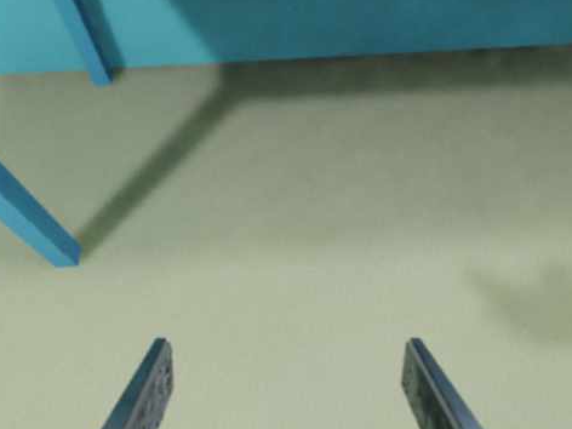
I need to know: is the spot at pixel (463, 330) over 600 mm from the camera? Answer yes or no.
Yes
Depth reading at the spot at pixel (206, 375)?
Approx. 720 mm
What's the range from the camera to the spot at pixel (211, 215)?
Approx. 891 mm
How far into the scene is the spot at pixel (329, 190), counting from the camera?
Approx. 930 mm
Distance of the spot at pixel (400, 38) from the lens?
Approx. 1141 mm
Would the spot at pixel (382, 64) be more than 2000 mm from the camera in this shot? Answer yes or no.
No
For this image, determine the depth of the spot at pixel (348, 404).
Approx. 701 mm
